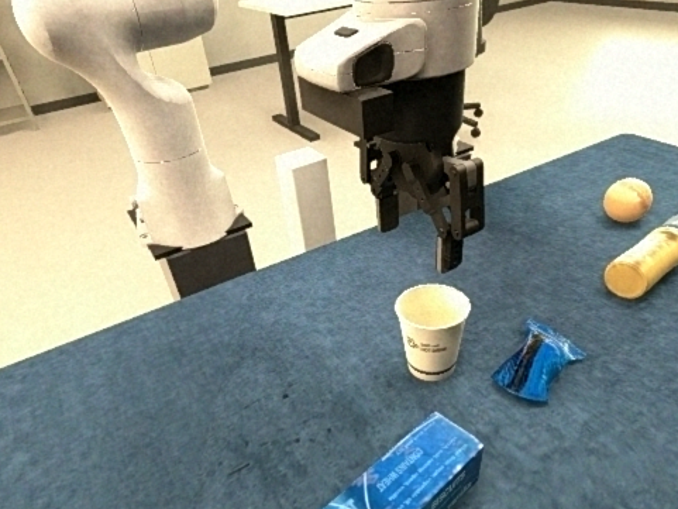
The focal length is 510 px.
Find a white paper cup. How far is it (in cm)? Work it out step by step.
Location: (437, 350)
Endpoints: (432, 284), (432, 380)
Span in the image = 380 − 284 = 96 px
Physical span ≈ 10.4 cm
Depth = focal length × physical span ÷ span in the image = 510 × 10.4 ÷ 96 = 55.2 cm
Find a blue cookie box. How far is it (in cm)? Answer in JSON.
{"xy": [447, 468], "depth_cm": 40.9}
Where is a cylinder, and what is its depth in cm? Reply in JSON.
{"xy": [666, 244], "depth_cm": 63.5}
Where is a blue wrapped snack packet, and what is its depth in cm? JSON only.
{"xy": [522, 377], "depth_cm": 52.8}
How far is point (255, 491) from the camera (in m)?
0.467
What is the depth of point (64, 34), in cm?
61.1
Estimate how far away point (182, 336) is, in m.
0.653
